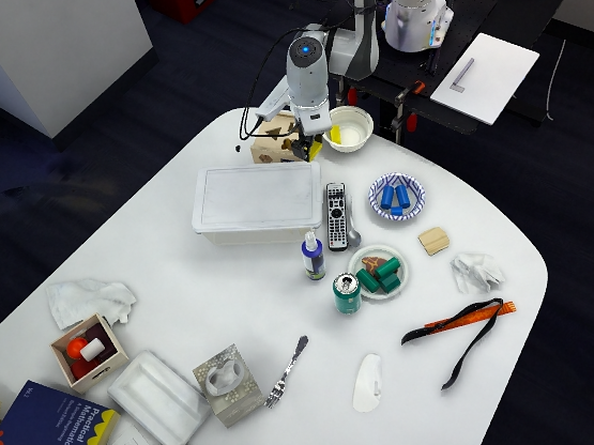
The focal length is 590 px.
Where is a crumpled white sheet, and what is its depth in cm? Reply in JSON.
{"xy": [91, 301], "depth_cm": 150.6}
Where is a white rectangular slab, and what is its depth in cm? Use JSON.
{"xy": [488, 76], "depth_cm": 163.0}
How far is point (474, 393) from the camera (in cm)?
132.1
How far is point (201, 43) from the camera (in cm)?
315.5
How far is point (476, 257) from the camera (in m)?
1.498
